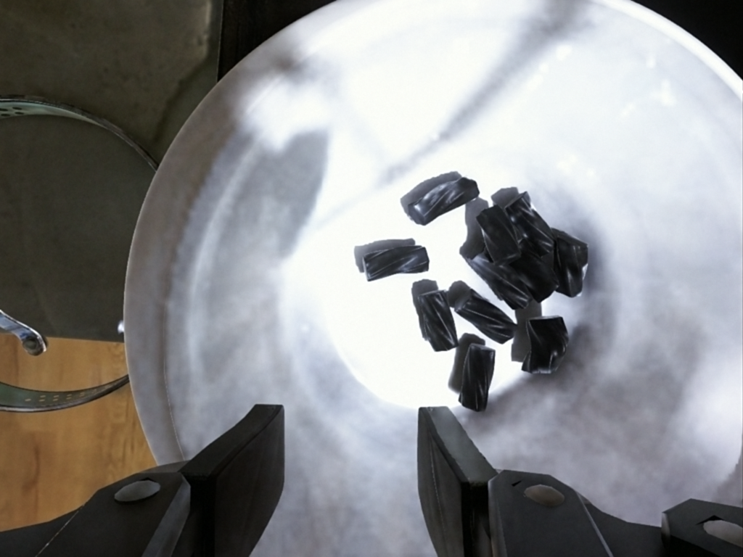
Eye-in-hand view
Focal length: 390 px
Give me the range from the camera to point (217, 125).
approx. 0.128 m
To point the jaws dead-on at point (217, 125), how much should they move horizontally and vertically in the tool frame?
left: 0.046 m, then up: 0.091 m
For a straight-on approach to point (346, 29), what lateral and vertical repositioning does the gripper need first?
left: 0.003 m, then up: 0.125 m
What's the straight-line gap from fingertip to point (236, 78)?
approx. 0.120 m
How far past the fingertips, in the pointing direction, is point (346, 29)?
approx. 0.034 m
